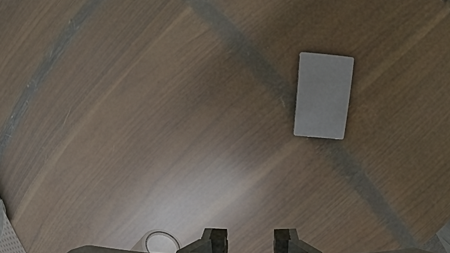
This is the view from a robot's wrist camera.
the thin rectangular slab L/R of the gripper: right
the spot at [150, 139] side relative to gripper (left/right): left
EE-frame vertical error the thin rectangular slab: 9.8 cm up
